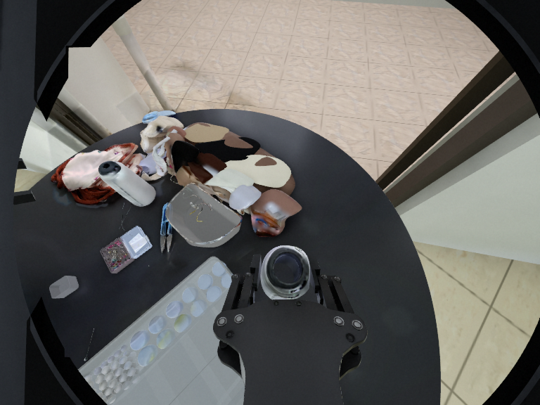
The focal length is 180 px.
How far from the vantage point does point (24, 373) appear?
0.033 feet

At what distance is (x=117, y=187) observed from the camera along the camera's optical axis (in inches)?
12.89

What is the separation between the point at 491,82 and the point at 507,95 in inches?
4.21

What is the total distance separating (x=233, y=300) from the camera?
0.130 meters

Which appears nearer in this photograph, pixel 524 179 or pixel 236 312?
pixel 236 312

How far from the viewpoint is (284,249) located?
5.92 inches

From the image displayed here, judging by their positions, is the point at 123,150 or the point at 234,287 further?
the point at 123,150

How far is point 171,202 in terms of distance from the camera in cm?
34.7

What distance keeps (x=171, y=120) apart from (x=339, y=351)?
57.1cm

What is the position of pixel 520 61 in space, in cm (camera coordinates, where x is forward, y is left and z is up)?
(1.0, -1.4, 0.8)

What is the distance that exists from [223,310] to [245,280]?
2.9 centimetres

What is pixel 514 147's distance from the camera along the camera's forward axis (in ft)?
1.534

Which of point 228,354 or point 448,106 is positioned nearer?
point 228,354

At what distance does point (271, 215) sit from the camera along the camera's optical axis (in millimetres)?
346

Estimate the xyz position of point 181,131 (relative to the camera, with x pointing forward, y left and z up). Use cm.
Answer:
(41.8, 20.1, 16.1)

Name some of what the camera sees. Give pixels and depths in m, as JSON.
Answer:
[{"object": "white thread cone", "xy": [275, 292], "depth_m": 0.147}]

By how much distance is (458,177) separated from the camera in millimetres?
611
